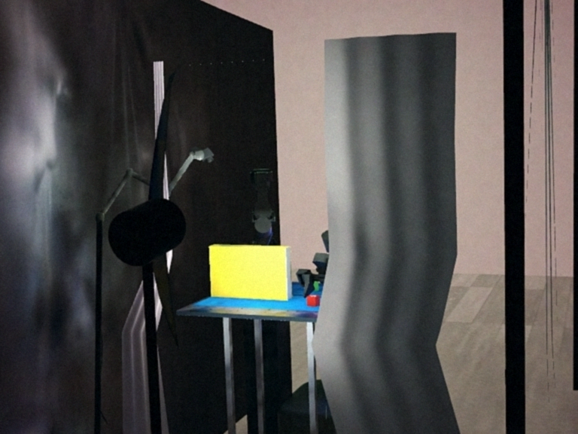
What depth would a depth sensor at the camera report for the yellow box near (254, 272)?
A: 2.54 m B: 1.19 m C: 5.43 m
A
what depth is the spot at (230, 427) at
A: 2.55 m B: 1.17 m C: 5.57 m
A
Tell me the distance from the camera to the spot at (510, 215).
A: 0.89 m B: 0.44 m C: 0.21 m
A
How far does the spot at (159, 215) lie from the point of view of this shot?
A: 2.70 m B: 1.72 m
B
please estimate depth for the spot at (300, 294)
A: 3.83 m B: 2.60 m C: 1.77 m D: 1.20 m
B
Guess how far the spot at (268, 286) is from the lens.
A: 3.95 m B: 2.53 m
B
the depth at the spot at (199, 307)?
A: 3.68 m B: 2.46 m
B
